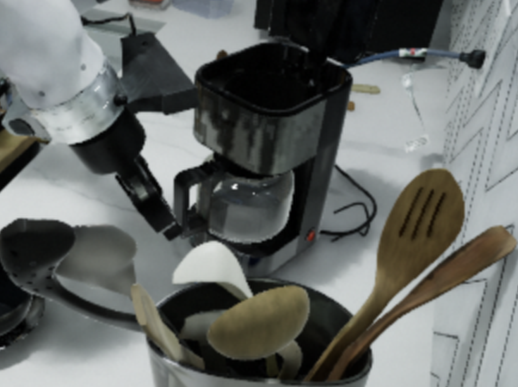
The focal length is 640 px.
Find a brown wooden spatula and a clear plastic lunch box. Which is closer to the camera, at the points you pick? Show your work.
Brown wooden spatula: at (468, 262), depth ≈ 54.5 cm
Clear plastic lunch box: at (195, 6), depth ≈ 149.6 cm
Depths: 54.5 < 149.6
Closer to the camera: brown wooden spatula
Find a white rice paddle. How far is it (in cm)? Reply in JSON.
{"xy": [198, 262], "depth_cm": 57.7}
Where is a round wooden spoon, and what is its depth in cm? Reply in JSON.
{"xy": [279, 327], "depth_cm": 40.5}
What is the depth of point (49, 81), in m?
0.560
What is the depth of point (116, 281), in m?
0.502
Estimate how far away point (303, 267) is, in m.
0.879
